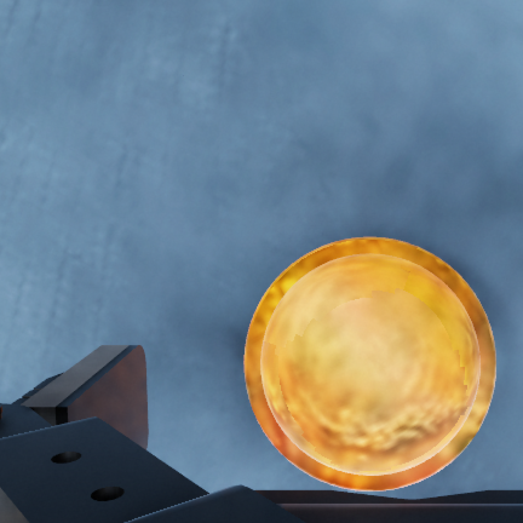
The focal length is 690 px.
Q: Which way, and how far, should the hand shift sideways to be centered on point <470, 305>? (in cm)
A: 2 centimeters right
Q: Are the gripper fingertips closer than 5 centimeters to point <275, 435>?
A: Yes
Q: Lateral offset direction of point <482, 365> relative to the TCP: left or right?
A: Right
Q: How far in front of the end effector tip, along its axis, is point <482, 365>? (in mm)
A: 8 millimeters
